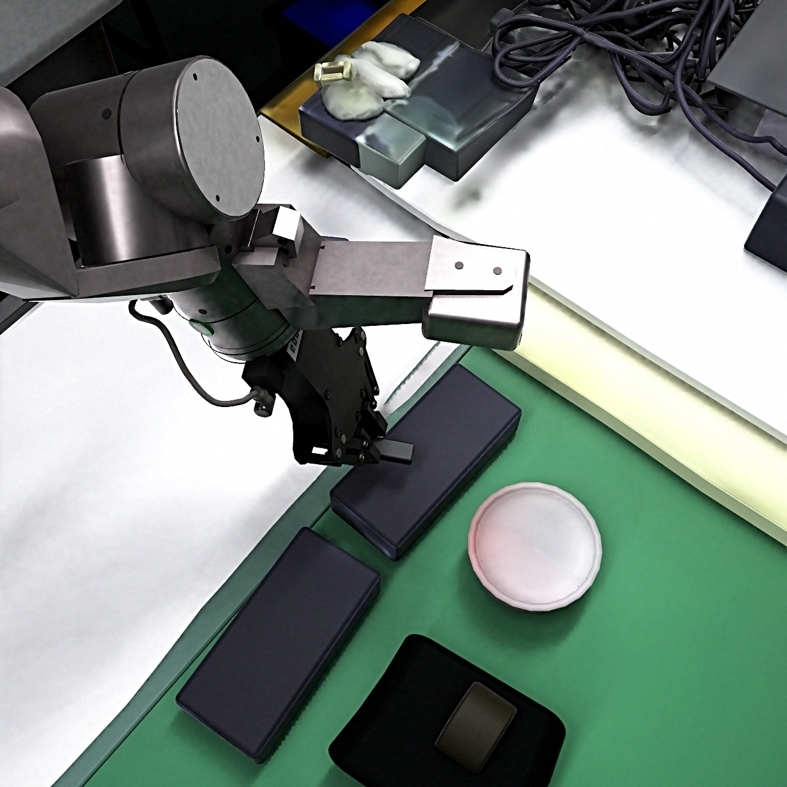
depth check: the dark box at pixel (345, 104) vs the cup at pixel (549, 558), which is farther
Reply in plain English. Given the dark box at pixel (345, 104) and the cup at pixel (549, 558), the farther one from the lens is the dark box.
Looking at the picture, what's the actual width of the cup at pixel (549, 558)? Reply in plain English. Measured across, the cup at pixel (549, 558) comes to 9 cm.
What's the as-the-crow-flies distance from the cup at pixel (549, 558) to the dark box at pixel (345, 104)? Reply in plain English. Measured in 3D, the distance from the cup at pixel (549, 558) to the dark box at pixel (345, 104) is 38 cm.
